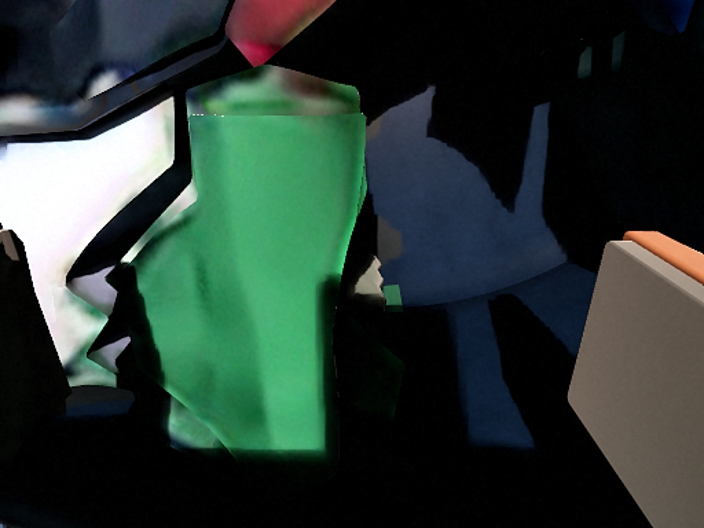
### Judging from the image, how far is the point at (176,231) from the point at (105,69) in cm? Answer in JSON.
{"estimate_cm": 3.4}

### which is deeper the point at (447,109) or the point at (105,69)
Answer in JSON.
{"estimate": "point at (447,109)"}

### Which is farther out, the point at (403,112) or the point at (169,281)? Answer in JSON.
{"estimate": "point at (403,112)"}

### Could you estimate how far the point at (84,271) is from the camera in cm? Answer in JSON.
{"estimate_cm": 9.8}

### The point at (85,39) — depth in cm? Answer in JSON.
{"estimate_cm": 9.0}

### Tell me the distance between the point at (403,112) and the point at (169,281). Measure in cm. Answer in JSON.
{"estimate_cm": 8.5}

